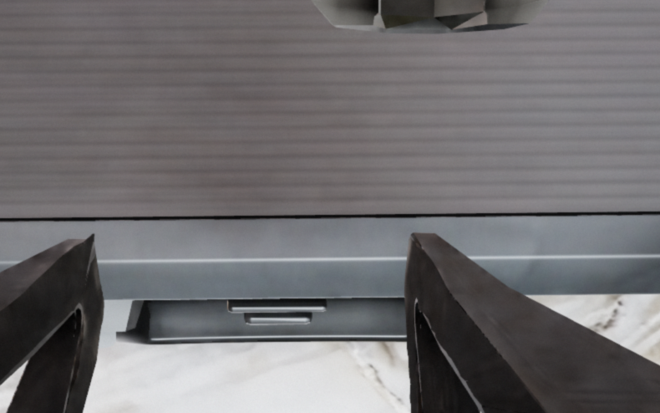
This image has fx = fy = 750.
Checking the point at (625,8) against the point at (491,290), the farther from the camera turns out to be the point at (625,8).
Measured from the camera, the point at (33,47) is 21.2 centimetres away.
Of the point at (47,354) and the point at (344,222), the one nearer the lens is the point at (47,354).
The estimated depth of the point at (394,211) from the camera is 21.3 centimetres.
distance from the point at (491,290) to the point at (344,222) is roughly 11.6 centimetres
Going straight from the point at (574,173) to the point at (47,354) covers 15.4 centimetres.
Along the camera's viewing axis, the point at (574,173) is 21.6 centimetres out.
The straight-line distance between the point at (625,8) and the point at (394,211) is 8.9 centimetres.
